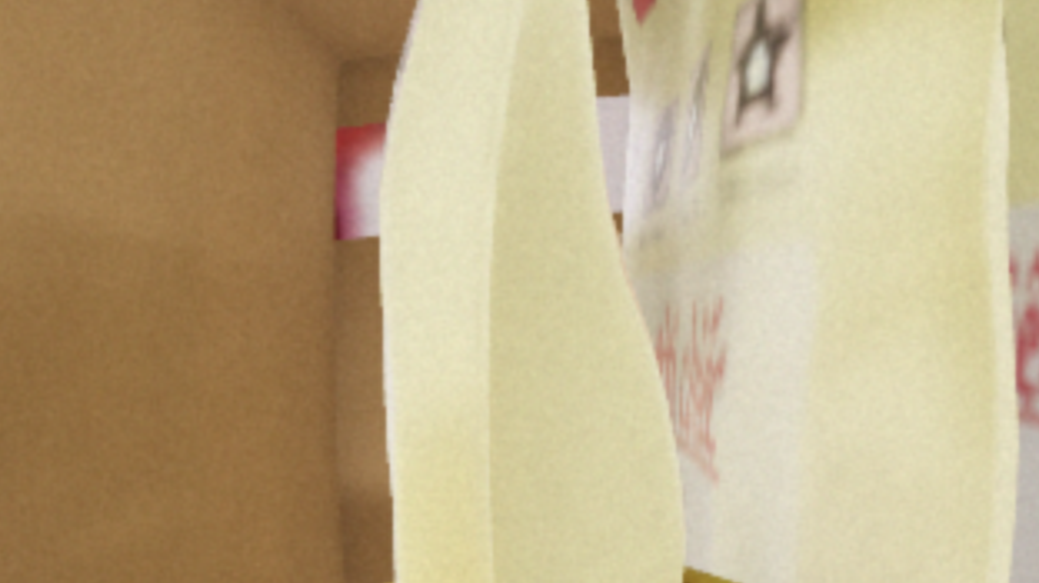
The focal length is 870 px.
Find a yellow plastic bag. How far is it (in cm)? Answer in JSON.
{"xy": [571, 478], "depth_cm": 5.9}
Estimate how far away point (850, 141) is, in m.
0.069
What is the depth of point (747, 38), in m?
0.085
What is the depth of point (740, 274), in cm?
8.8
